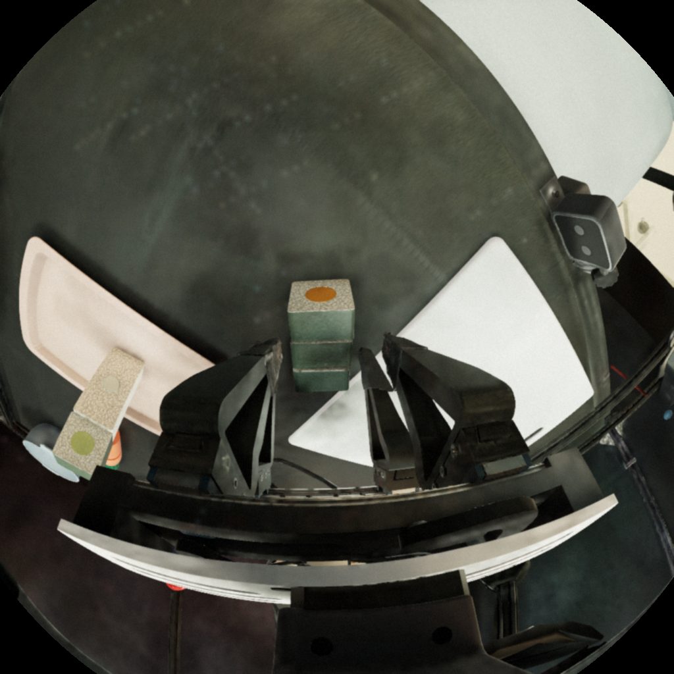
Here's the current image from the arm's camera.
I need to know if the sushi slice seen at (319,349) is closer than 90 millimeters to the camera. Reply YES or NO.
NO
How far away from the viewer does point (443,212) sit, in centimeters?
About 15.7 centimeters.
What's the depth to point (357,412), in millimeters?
261 millimeters, roughly.
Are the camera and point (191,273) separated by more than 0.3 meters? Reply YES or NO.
NO
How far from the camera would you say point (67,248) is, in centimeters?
Roughly 14.0 centimeters from the viewpoint.
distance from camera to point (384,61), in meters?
It's about 0.099 meters away.
